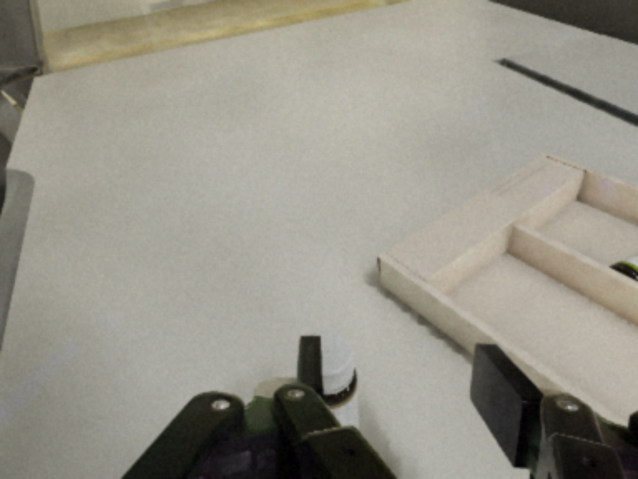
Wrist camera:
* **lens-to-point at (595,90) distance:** 20.4 inches
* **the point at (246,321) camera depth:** 11.8 inches
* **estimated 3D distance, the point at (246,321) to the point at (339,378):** 5.2 inches
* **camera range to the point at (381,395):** 10.0 inches
